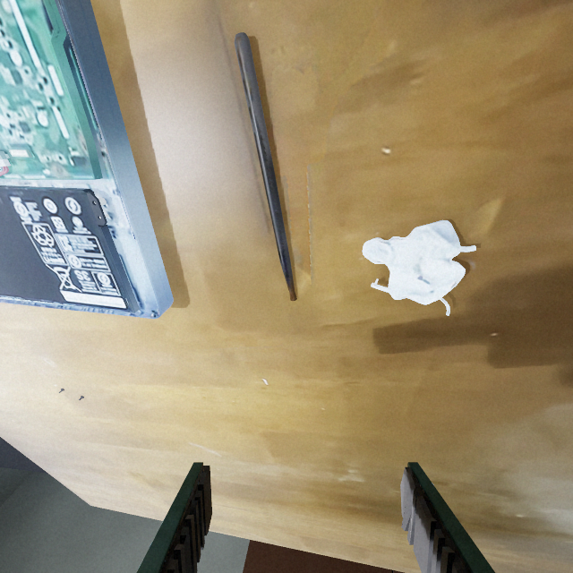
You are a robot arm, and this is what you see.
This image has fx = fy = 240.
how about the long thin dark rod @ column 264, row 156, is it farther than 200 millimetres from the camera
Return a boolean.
False
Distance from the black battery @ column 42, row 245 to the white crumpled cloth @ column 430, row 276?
255 millimetres
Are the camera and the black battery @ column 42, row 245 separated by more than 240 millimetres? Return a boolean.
False
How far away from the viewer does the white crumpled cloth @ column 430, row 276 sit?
140 millimetres
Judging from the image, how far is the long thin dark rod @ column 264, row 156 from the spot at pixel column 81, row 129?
93 millimetres
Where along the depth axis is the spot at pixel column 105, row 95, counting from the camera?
123 millimetres
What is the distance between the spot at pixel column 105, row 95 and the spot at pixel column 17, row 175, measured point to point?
76 millimetres
